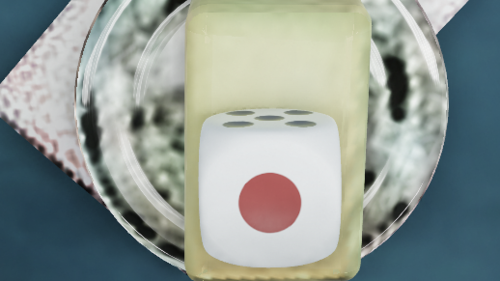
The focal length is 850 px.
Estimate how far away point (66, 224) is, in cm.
17.8
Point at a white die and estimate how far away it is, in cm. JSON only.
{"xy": [257, 217], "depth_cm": 10.2}
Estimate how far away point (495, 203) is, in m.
0.17
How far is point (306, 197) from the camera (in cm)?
10.1
